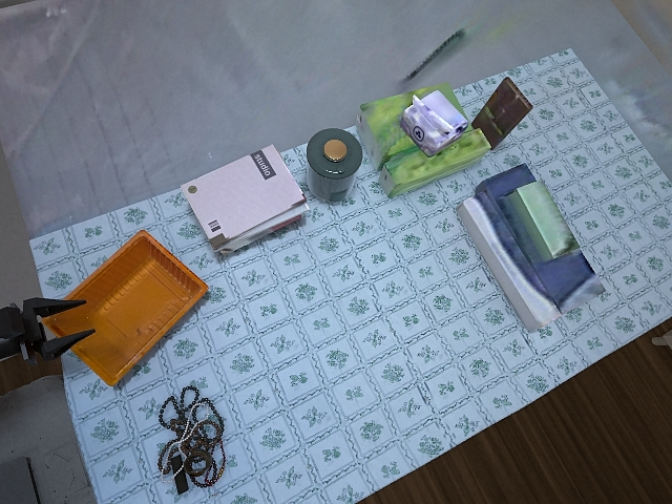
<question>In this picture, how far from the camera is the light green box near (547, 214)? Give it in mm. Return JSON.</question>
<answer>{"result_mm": 872}</answer>
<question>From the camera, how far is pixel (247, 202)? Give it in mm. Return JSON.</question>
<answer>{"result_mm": 823}</answer>
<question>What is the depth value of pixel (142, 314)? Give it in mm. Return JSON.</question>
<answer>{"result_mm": 830}</answer>
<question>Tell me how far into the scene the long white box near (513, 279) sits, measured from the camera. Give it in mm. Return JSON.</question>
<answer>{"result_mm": 863}</answer>
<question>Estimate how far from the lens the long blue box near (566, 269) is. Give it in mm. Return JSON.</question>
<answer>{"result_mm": 879}</answer>
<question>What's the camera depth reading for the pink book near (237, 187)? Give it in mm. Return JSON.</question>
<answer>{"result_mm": 830}</answer>
